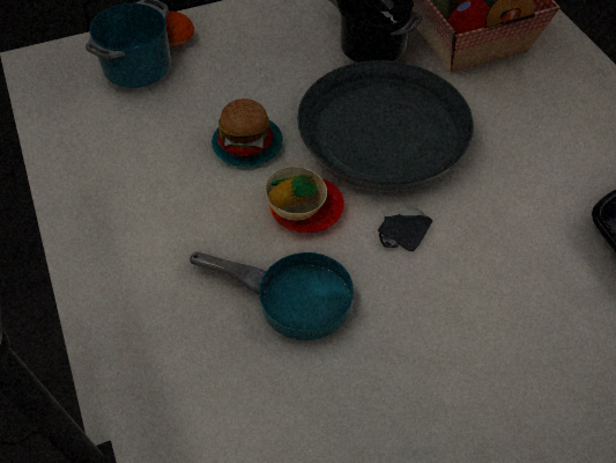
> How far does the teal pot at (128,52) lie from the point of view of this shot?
1085 mm
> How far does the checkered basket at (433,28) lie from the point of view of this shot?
1151 mm
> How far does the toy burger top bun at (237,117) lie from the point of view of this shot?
1014 mm
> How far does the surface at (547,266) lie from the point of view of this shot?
944 mm
